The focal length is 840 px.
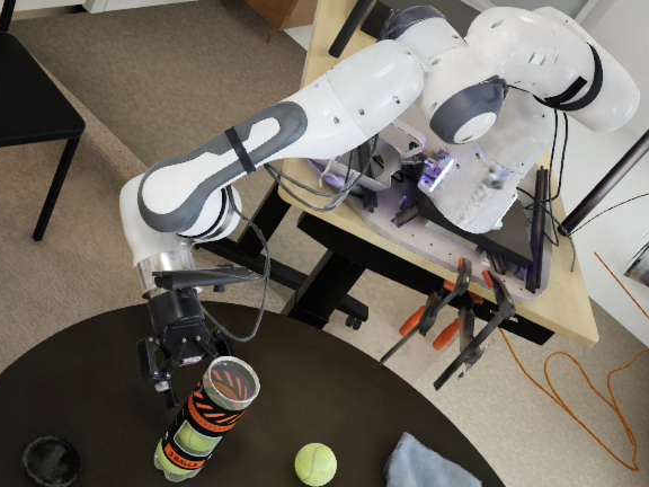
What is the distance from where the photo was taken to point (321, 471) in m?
1.309

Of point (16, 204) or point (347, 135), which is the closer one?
point (347, 135)

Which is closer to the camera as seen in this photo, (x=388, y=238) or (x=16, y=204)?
(x=388, y=238)

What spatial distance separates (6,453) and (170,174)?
1.439 ft

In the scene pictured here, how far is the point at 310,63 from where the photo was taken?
185.8 cm

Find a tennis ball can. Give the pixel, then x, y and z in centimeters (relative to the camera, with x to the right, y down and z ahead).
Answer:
(224, 390), at (-14.2, 21.0, 119.5)

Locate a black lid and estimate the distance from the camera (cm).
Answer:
(44, 460), 114.0 cm

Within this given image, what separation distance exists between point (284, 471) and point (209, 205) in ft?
1.546

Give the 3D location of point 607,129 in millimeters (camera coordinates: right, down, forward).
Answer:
(460, -186, 1375)

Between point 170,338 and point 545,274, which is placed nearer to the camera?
point 170,338

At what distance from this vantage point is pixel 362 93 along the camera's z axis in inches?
43.94

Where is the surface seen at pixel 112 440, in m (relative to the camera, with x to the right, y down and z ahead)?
(-0.311, 0.288, 1.224)

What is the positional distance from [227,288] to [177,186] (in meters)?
1.657

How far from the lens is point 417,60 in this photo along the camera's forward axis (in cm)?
114.1

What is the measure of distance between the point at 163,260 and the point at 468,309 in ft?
2.092

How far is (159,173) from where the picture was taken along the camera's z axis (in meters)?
1.121

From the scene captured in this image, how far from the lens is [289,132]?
1.105 m

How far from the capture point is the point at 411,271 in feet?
5.249

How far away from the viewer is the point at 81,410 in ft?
4.046
